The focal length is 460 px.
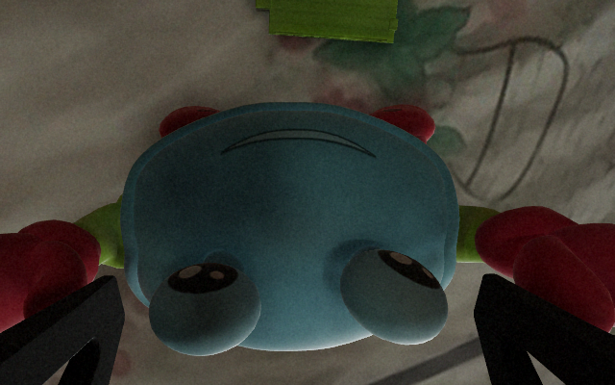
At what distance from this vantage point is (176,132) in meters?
0.15

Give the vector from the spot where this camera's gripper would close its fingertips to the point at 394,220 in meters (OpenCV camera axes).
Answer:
(0.027, -0.017, 0.019)

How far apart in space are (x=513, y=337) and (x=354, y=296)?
0.04 meters

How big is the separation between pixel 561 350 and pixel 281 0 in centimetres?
17.7

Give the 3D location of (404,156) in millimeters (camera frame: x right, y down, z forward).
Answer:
(31, -12, 146)

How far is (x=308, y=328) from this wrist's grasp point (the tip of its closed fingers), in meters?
0.03

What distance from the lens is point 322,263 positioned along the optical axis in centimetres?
12.6

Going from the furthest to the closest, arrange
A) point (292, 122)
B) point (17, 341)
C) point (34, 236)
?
1. point (292, 122)
2. point (34, 236)
3. point (17, 341)

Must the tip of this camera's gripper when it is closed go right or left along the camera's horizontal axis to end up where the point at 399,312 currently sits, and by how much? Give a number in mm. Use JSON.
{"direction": "right", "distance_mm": 21}

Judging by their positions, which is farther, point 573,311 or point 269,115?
point 269,115

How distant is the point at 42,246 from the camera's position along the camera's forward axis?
0.384 ft

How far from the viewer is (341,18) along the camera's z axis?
0.21 metres

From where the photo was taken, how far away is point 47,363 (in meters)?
0.08

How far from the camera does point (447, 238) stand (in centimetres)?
14.7

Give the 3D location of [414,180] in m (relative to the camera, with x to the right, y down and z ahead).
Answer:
(0.033, -0.004, 0.141)

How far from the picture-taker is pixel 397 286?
99 millimetres

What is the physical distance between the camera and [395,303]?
98 mm

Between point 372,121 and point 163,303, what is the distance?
0.09 metres

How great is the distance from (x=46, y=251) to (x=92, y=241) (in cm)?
1.9

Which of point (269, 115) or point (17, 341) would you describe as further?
point (269, 115)

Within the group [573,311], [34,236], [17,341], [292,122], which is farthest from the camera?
[292,122]

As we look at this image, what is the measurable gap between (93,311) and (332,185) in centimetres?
6.7

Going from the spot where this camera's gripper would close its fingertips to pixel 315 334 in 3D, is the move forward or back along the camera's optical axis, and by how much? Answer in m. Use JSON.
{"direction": "forward", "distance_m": 0.023}

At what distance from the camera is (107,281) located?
10.4 cm

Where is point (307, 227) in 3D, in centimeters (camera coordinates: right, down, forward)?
(0.0, 1.0, 12.5)

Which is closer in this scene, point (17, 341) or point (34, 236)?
point (17, 341)

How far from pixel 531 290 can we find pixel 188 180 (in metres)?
0.10
